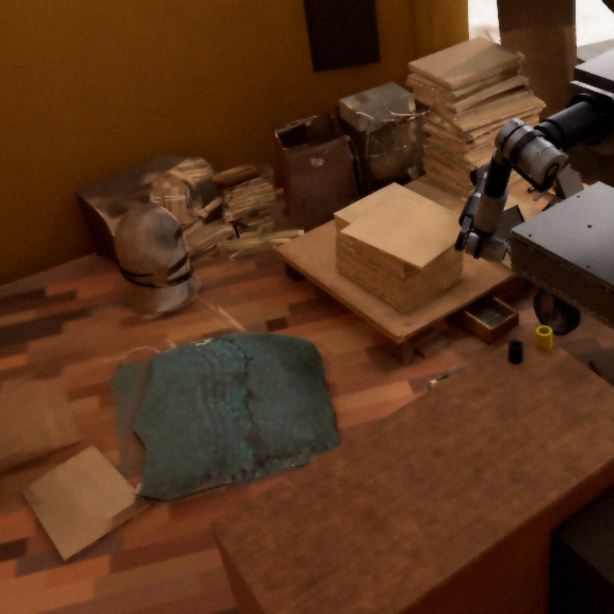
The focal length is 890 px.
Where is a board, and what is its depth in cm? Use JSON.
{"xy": [68, 502], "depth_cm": 240.4}
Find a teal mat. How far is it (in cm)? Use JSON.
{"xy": [277, 401], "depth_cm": 254.4}
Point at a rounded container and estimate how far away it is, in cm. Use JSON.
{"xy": [161, 257], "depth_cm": 291.6}
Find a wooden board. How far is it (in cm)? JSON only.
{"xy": [479, 62], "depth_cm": 309.4}
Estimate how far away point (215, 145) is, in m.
3.395
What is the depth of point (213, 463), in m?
2.406
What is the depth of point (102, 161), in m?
3.228
